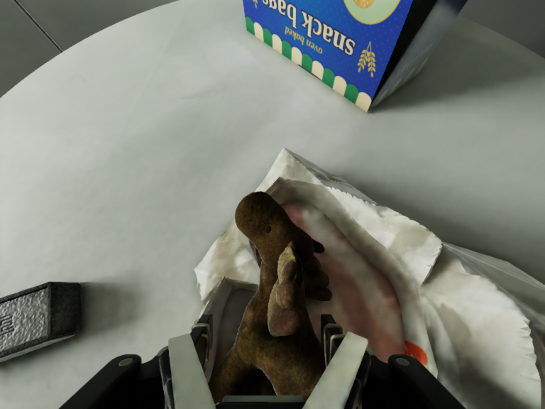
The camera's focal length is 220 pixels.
[request] How far away does the dark grey rectangular block seen at <59, 304> sit from the point where this was shot in metres?
[reply] 0.196
[request] depth of the point at <170, 57>
[metres]
[reply] 0.342
[request] need distance the dark grey rectangular block seen at <59, 304> to the point at <298, 123>
[metres]
[reply] 0.310
[request] Range to the point at <135, 52> in metres?
[reply] 0.348
[request] Which is nearest the camera out of the point at <298, 123> and the point at <456, 388>?
[reply] point at <456, 388>
[request] is the point at <380, 408> closer than 0.2 metres to the camera
Yes or no?
[reply] Yes
[request] Depth reading at the point at <152, 368> in metres?
[reply] 0.102
